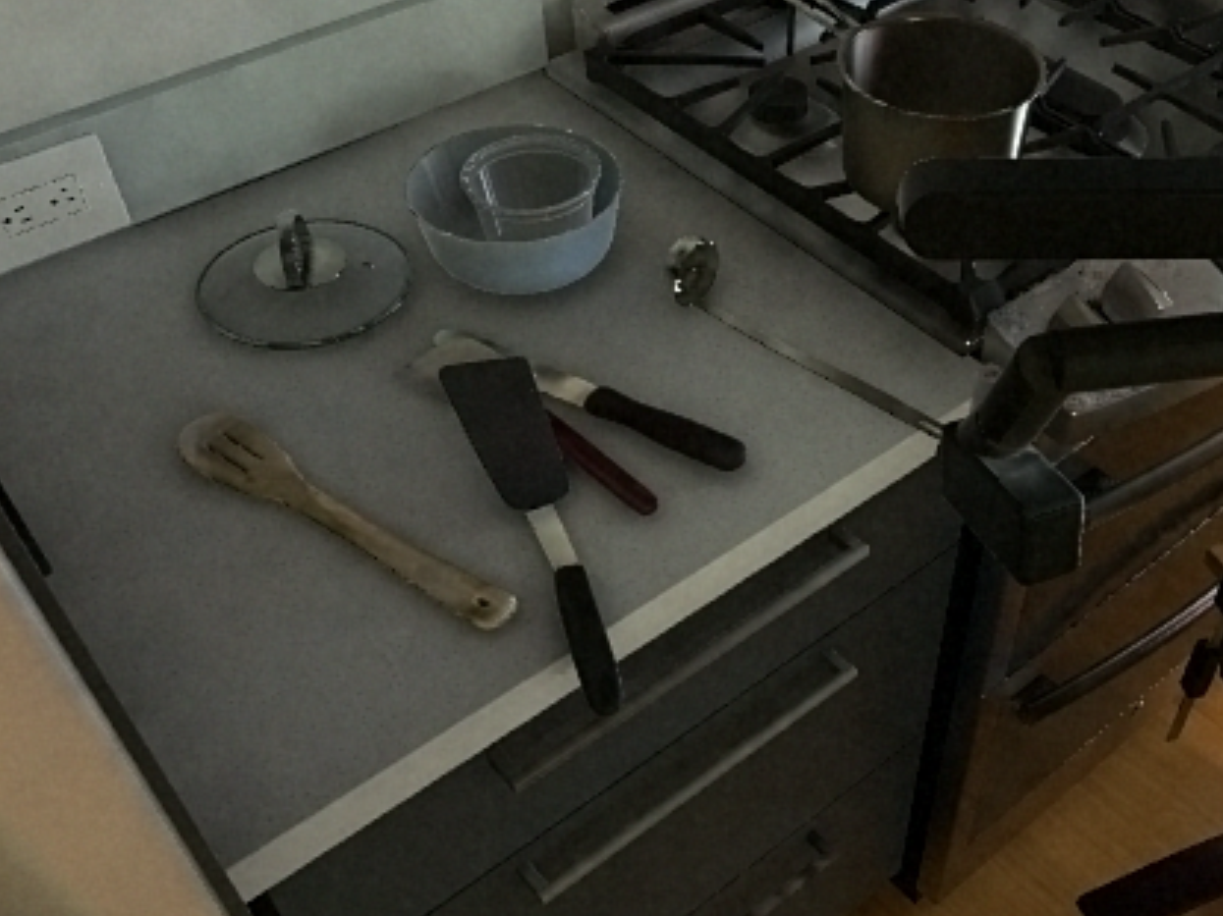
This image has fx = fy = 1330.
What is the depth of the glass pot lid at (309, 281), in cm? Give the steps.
Physical size ~ 17.5 cm
Opposite edges: (197, 281), (412, 281)
Size in pixels = 412 - 197 = 215 px
Distance from the camera = focal length * physical size / size in pixels = 1330 * 17.5 / 215 = 108.3 cm
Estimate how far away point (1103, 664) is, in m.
1.46
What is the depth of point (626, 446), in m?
1.00
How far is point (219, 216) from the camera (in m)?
1.17
